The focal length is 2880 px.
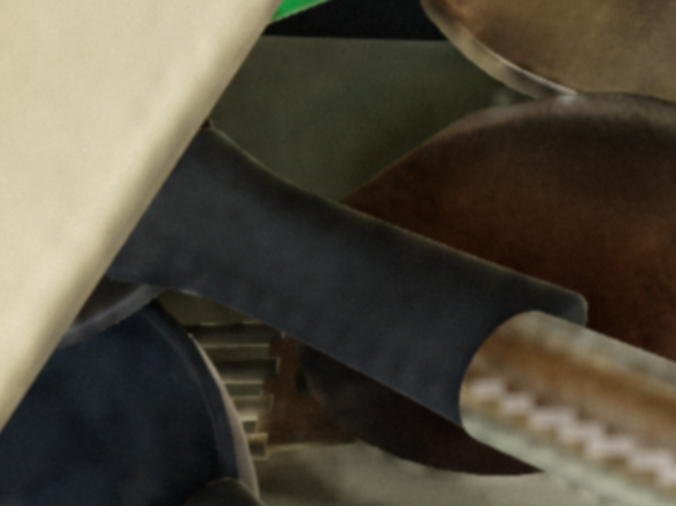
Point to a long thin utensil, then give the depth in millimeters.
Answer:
(561,379), 282 millimeters

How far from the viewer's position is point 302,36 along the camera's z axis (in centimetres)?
42.0

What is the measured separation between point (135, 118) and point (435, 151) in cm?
21.3

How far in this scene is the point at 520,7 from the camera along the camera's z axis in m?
0.357

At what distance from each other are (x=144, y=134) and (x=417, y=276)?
0.158m

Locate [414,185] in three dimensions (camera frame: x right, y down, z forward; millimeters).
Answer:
(9, -8, 356)

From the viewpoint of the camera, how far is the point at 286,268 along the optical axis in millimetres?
307

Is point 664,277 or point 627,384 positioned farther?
point 664,277

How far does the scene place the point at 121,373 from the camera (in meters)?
0.342

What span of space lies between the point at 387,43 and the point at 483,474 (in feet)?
0.291

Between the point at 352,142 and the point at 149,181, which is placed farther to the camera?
the point at 352,142

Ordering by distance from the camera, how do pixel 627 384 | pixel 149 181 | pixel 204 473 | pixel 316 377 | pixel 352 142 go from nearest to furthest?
pixel 149 181 → pixel 627 384 → pixel 204 473 → pixel 316 377 → pixel 352 142

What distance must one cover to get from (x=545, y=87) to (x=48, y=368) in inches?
2.73

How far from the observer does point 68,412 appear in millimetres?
349

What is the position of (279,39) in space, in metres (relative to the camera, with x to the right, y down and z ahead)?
(-0.009, -0.031, 0.422)

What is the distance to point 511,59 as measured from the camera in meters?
0.352

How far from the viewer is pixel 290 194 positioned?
0.315 metres

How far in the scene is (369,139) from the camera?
397mm
